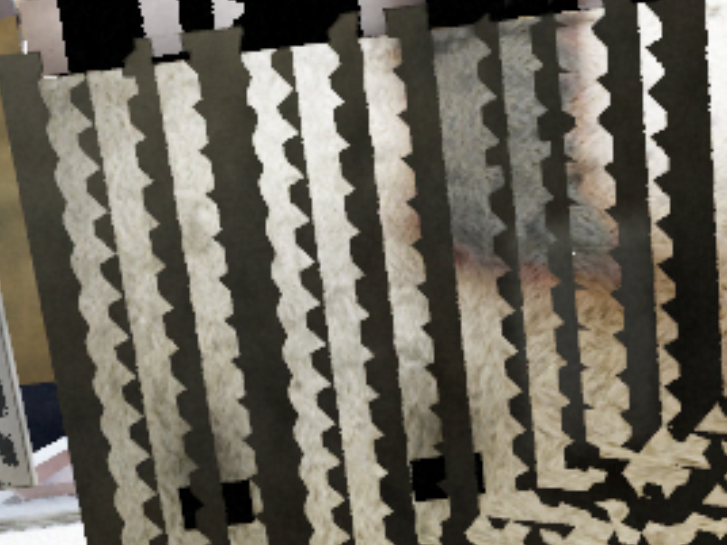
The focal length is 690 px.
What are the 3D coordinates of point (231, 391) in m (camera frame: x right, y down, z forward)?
(-0.124, 0.117, 0.641)

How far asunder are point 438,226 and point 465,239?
35 millimetres

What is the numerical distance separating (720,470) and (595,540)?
0.13 metres

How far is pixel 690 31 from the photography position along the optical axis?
2.066 feet

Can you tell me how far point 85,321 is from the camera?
0.62 m

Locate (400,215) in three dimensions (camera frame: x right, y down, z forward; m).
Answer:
(0.034, -0.045, 0.644)

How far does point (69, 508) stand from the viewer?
0.81 meters

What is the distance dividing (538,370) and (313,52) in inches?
13.78

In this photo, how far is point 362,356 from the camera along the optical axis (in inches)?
25.27

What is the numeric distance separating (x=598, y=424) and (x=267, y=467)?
316mm

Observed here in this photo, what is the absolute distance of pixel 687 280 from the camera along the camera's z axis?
24.64 inches

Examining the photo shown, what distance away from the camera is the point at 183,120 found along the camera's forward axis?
25.35 inches

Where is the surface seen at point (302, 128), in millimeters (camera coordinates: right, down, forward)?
(-53, -117, 626)

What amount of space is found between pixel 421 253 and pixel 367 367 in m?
0.11

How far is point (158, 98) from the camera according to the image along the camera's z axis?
0.63 metres

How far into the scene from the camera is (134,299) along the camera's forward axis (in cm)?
64.1

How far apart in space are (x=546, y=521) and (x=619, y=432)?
0.11m

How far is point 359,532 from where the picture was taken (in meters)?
0.64
